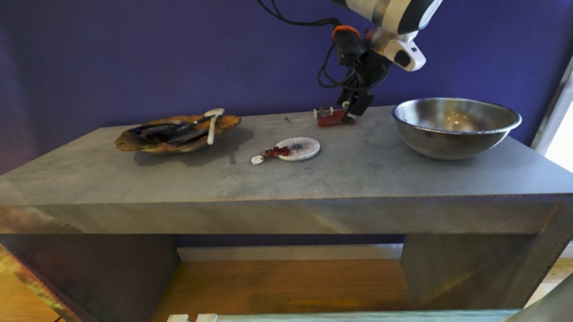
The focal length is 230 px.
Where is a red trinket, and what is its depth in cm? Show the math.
Position in the image: (253, 160)
Endpoints: (250, 159), (288, 148)
Size in pixels = √((288 - 250)² + (159 - 148)²) = 40 px
True size ≈ 8.6 cm
Distance from the camera = focal length × true size / size in pixels = 230 × 8.6 / 40 = 49.5 cm
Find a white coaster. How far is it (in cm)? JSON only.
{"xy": [310, 147], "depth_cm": 52.1}
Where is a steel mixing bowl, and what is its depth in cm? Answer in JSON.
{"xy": [430, 119], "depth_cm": 52.4}
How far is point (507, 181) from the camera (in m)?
0.365
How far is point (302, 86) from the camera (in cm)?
74.3
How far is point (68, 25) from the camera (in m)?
0.701
